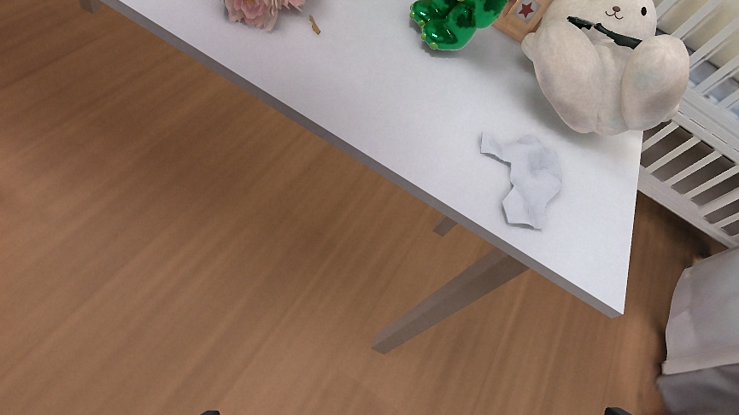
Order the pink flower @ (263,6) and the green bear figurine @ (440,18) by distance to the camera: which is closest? The pink flower
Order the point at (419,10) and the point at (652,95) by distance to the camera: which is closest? The point at (652,95)
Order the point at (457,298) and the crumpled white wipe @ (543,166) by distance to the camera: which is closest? The crumpled white wipe @ (543,166)
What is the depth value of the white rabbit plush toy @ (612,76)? ~22.3 in
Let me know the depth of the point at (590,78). ~21.5 in
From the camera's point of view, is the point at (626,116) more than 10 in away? Yes
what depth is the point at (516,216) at ~20.2 in
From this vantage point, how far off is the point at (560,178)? ~22.9 in
